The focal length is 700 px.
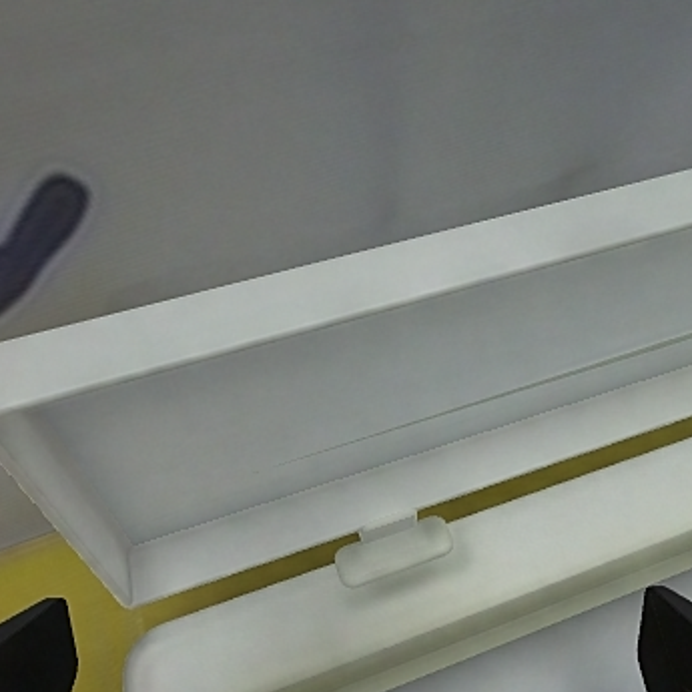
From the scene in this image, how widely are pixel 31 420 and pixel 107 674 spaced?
141 millimetres

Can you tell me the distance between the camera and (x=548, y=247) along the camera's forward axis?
0.347 feet

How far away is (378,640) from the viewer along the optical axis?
150 mm

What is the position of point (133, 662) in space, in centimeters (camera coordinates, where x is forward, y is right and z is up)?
(15.0, -4.3, -6.5)

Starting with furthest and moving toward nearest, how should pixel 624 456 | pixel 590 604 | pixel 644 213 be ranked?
1. pixel 624 456
2. pixel 590 604
3. pixel 644 213

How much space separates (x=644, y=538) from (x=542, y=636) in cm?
3.4

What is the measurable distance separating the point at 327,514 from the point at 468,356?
0.048 metres

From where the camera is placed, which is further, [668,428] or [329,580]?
[668,428]

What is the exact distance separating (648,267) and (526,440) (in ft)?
0.168

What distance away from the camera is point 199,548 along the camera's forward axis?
0.502 ft

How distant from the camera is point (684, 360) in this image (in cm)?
16.9

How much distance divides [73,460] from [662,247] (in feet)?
0.374

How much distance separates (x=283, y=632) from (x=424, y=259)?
0.090m

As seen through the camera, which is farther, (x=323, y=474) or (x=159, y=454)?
(x=323, y=474)

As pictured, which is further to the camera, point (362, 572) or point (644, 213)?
point (362, 572)

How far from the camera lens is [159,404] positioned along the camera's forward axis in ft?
0.393

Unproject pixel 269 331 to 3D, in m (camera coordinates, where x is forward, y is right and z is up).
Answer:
(0.098, -0.010, 0.002)

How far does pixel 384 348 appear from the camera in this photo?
127 millimetres

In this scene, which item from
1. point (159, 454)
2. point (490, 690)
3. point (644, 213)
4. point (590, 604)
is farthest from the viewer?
point (590, 604)

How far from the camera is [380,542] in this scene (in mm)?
159

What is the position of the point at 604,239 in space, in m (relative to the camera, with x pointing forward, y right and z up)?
(0.106, 0.040, 0.017)

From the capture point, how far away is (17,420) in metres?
0.107

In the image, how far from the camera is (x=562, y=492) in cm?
16.6
